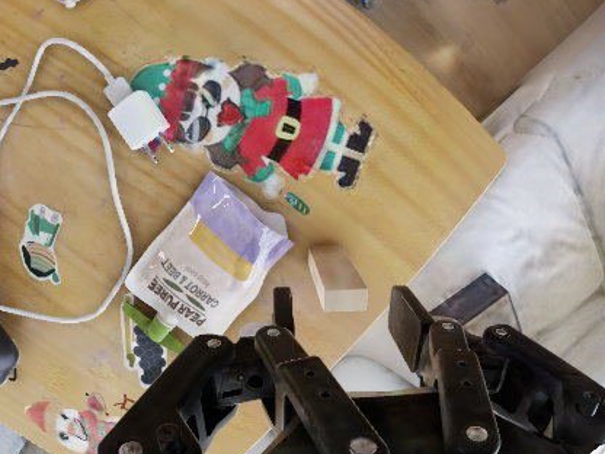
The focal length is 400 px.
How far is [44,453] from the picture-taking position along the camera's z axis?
35.27 inches

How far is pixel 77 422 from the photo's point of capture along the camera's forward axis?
12.21 inches

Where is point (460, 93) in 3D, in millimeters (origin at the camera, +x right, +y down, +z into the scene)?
(513, -442, 1185)

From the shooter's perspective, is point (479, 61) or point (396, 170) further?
point (479, 61)

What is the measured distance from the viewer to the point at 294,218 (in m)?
0.28

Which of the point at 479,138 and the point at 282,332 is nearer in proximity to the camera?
the point at 282,332

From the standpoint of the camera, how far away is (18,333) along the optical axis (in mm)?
278

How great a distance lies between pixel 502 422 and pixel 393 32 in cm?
124.4

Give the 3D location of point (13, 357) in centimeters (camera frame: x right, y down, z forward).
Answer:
(-23.5, 10.0, 25.0)

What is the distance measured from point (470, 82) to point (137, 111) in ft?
4.03

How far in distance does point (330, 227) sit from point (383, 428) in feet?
0.68

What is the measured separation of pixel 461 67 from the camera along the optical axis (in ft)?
3.81

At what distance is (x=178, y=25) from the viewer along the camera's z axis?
23.3cm

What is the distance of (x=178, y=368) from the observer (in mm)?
99

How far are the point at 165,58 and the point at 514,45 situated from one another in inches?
52.53

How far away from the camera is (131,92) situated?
0.735ft

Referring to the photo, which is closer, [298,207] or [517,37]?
[298,207]

